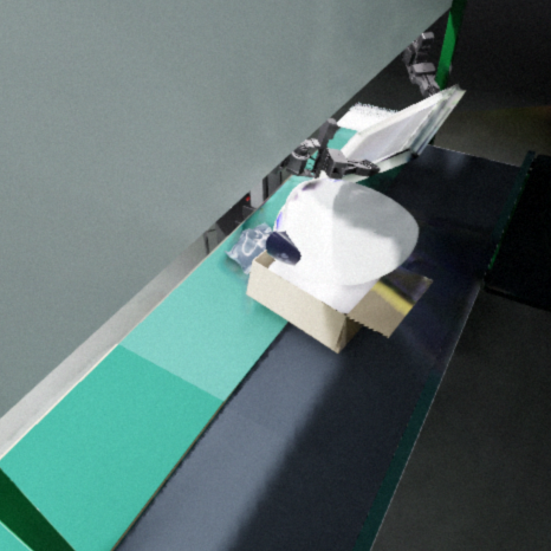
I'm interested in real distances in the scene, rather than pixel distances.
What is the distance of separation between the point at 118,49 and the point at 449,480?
1731mm

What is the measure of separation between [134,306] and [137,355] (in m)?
1.16

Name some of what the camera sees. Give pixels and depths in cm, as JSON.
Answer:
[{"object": "brown cardboard box", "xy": [318, 322], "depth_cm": 122.8}]

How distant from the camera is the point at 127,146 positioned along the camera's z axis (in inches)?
25.05

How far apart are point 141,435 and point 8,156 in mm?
778

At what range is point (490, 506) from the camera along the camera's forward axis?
5.490 feet

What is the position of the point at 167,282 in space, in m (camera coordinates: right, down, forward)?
(-0.556, 0.033, 2.497)

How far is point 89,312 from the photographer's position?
2.240 feet

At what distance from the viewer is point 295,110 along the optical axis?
39.79 inches

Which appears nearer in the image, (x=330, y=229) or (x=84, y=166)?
(x=84, y=166)

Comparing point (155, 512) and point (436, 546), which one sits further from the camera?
point (436, 546)

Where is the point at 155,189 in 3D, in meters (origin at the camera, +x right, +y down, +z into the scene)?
(-0.177, -0.126, 0.715)

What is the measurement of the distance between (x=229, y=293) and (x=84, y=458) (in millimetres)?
574

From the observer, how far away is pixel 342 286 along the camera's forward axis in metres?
1.25

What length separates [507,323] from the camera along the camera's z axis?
225.5cm

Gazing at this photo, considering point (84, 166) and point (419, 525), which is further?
point (419, 525)

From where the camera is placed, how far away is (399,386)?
3.970 feet

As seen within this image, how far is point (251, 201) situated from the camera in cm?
227.5
